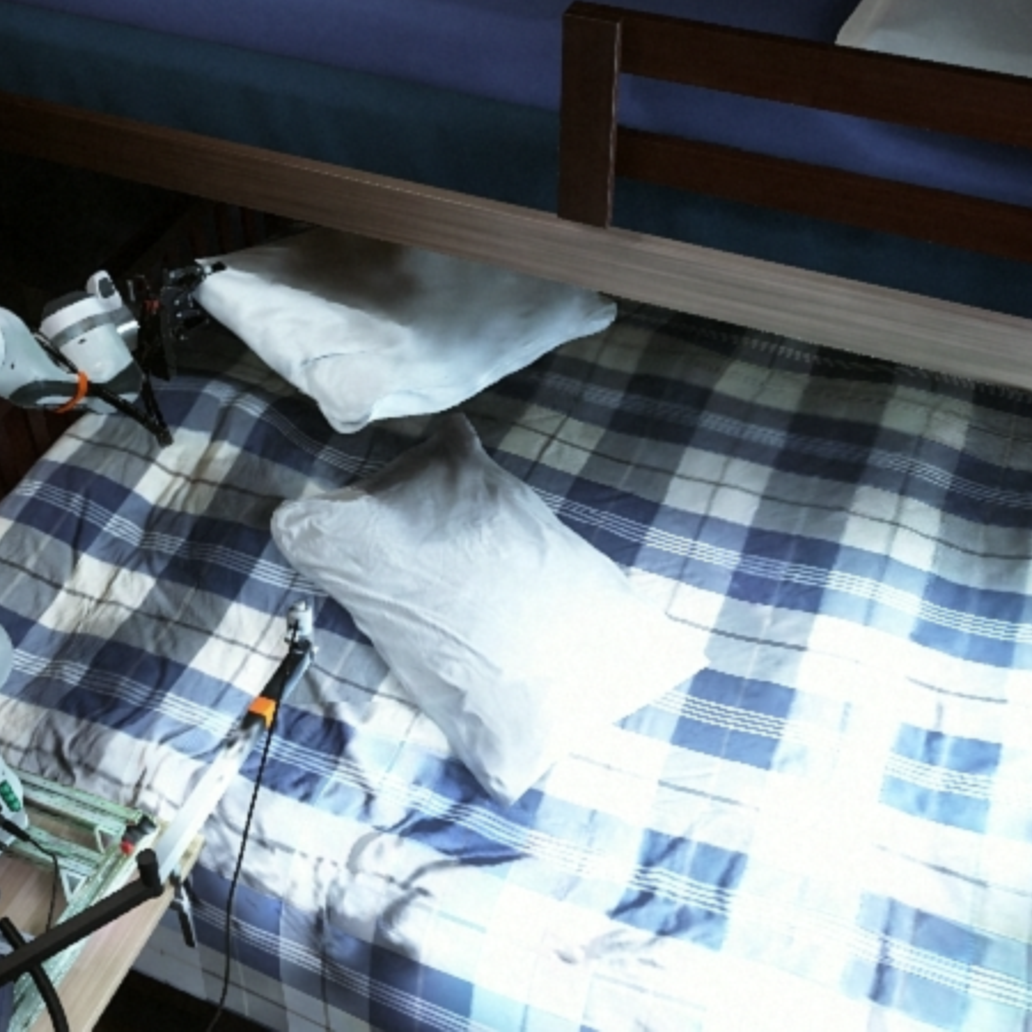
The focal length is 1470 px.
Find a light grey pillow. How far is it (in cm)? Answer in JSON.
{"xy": [439, 576], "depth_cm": 236.4}
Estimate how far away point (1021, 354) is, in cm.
174.2
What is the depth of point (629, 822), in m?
2.156
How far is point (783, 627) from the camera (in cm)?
241.4
